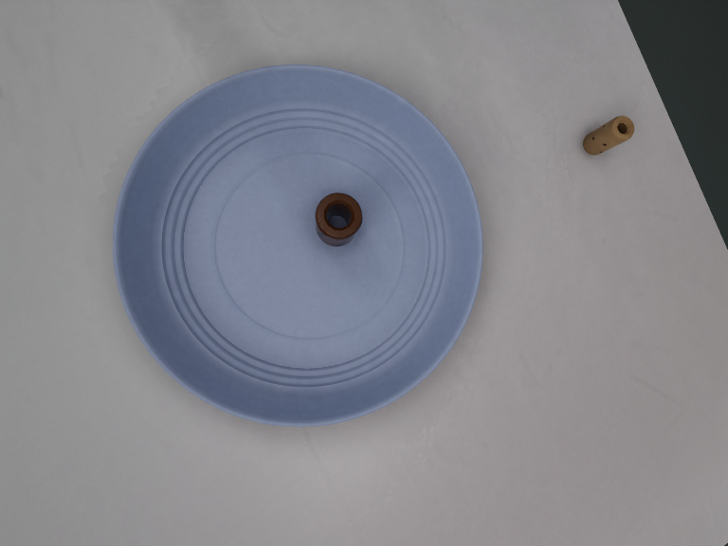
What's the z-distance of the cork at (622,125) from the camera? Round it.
22 centimeters
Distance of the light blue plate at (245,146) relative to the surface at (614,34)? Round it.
28 centimeters
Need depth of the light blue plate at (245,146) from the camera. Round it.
21 centimeters
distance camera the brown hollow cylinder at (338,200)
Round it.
18 centimeters
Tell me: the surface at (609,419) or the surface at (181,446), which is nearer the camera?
The surface at (181,446)
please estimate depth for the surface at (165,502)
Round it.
19 centimeters
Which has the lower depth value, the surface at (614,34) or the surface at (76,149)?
The surface at (76,149)
